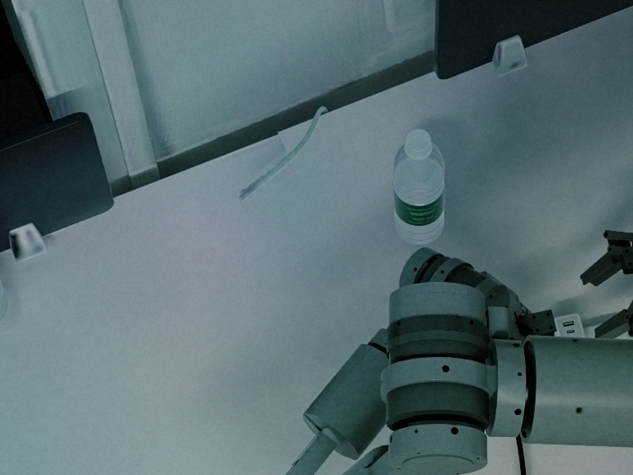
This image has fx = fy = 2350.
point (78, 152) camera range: 9.0 ft
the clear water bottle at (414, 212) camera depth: 9.1 ft
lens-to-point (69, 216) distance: 9.4 ft
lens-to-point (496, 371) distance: 6.6 ft
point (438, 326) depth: 6.5 ft
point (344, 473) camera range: 7.1 ft
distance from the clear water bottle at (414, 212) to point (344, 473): 2.2 ft
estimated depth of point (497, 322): 6.7 ft
